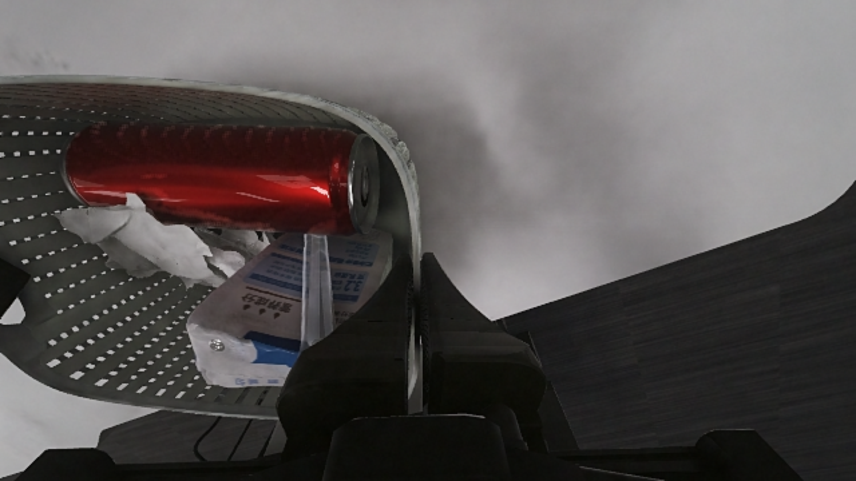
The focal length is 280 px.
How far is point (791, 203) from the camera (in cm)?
18.4
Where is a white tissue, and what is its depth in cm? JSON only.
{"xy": [126, 241], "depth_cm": 14.8}
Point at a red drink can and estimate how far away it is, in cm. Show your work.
Location: (234, 158)
Opposite edges: (216, 228), (222, 124)
Apparent size = √((222 − 216)² + (228 − 124)²) = 104 px
Actual size ≈ 5.3 cm
Distance = focal length × actual size ÷ apparent size = 280 × 5.3 ÷ 104 = 14.3 cm
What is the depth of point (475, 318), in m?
0.074
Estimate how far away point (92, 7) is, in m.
0.167
